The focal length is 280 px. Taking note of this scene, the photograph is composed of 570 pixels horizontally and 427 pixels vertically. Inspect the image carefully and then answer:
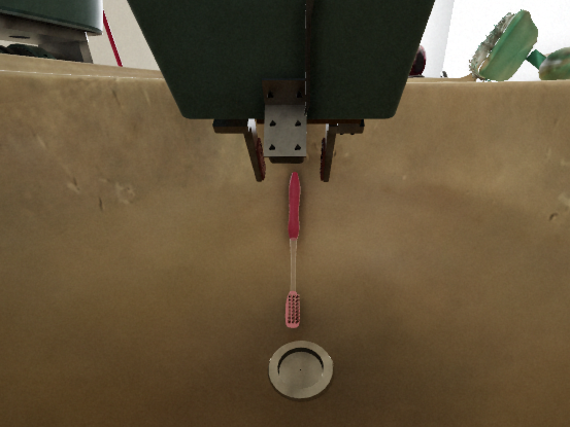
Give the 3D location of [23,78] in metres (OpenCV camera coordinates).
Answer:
(-0.204, -0.105, 0.233)

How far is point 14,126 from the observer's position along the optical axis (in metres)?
0.226

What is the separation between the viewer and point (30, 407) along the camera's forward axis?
146mm

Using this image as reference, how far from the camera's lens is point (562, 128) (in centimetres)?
21.1

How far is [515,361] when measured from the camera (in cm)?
16.6

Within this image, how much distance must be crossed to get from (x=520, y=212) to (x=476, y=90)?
0.128 meters

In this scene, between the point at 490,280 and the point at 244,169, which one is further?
the point at 244,169

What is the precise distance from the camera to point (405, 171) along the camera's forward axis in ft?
1.033

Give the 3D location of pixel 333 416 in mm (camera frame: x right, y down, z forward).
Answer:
(32, 134, 178)

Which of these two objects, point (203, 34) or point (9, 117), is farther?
point (9, 117)

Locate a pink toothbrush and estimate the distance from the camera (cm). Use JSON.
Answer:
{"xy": [295, 183], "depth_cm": 33.6}

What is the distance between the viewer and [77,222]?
0.242m

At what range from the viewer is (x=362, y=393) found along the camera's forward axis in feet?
0.624

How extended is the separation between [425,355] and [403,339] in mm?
21

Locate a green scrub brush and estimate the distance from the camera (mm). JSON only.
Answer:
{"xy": [499, 59], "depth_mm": 284}

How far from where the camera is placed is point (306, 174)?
0.356 metres

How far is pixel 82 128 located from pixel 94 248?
0.112 m

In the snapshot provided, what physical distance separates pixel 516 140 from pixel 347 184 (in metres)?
0.168

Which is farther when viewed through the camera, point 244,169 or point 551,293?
point 244,169
